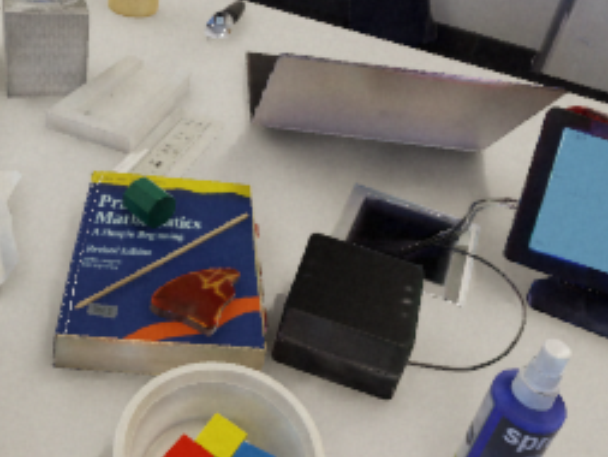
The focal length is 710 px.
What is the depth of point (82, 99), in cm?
96.1
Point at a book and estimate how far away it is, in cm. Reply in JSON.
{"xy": [106, 248], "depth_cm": 69.7}
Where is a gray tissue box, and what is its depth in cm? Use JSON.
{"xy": [56, 61], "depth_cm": 97.8}
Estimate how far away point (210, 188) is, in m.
0.80
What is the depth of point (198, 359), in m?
0.62
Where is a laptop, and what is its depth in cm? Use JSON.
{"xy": [395, 116], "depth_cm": 94.1}
